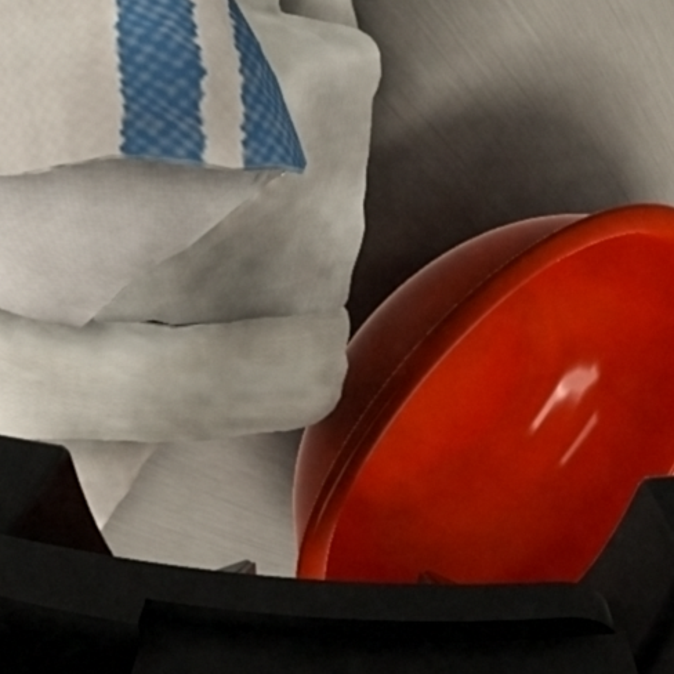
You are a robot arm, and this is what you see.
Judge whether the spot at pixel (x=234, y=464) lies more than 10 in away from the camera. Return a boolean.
false

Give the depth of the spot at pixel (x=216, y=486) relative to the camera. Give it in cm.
about 21.3 cm

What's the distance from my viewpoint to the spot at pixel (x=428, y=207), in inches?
about 7.9 in

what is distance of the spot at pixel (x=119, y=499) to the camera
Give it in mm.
about 155 mm

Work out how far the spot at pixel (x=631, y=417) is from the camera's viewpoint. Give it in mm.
about 252 mm

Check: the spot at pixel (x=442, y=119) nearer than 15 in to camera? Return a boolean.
true

